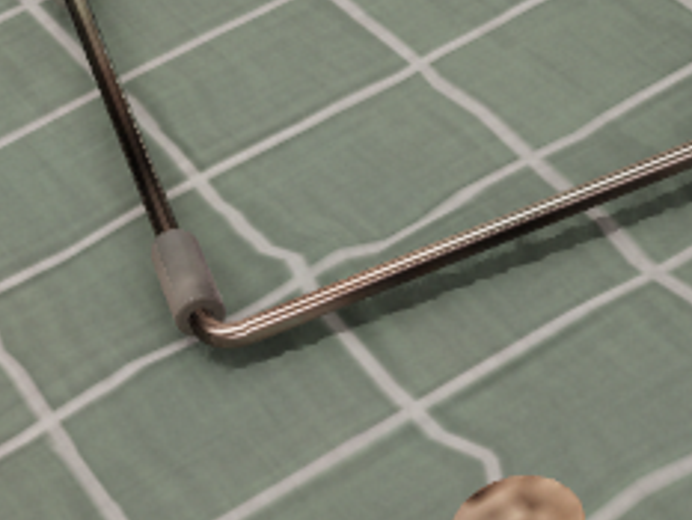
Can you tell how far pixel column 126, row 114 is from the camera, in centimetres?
42.9

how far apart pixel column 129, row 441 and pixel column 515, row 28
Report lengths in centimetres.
11.5

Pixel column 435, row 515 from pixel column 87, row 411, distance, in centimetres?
6.7

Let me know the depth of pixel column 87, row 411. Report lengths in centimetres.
38.0

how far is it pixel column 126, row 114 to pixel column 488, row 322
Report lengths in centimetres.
9.2

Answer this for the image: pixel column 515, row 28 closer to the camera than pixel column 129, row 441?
No

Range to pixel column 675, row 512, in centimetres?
33.5

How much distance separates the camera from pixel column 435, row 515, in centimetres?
34.5

